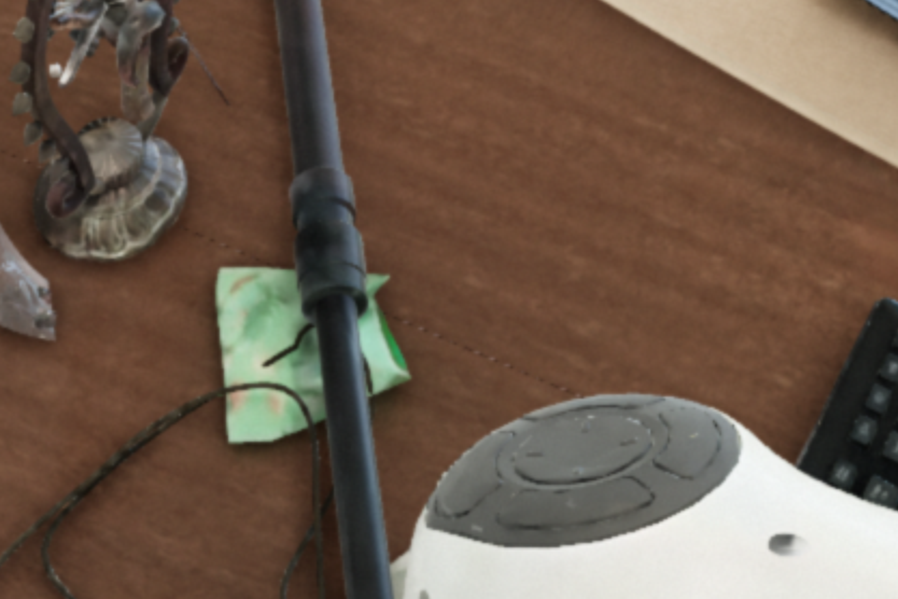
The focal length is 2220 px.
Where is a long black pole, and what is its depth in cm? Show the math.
Pixel: (334, 298)
Edge pixels: (297, 278), (365, 268)
Span in pixels = √((365 - 297)² + (278 - 268)²) = 69 px
Actual span ≈ 3.1 cm
Distance = focal length × actual span / span in pixels = 2220 × 3.1 / 69 = 99.7 cm
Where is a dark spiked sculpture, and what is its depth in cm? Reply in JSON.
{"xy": [115, 188], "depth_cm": 106.5}
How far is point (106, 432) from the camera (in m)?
1.003
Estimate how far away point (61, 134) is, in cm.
98.9
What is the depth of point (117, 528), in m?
0.969
